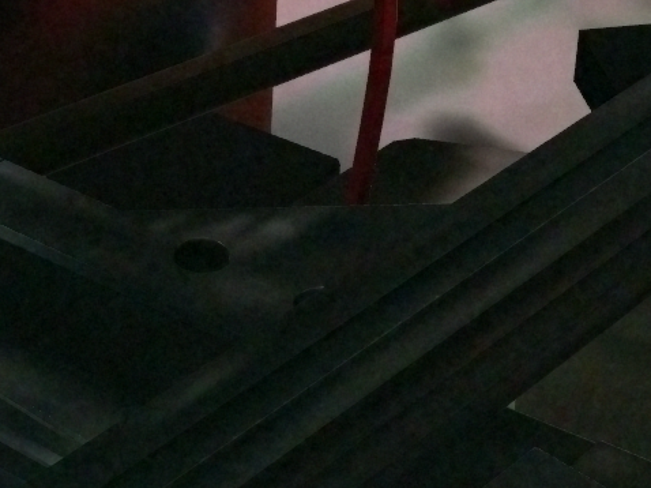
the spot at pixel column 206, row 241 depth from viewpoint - 384 mm
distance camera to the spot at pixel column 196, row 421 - 320 mm
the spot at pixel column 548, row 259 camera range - 356 mm
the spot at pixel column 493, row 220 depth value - 366 mm
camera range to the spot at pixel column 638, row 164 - 381 mm
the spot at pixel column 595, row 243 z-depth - 365 mm
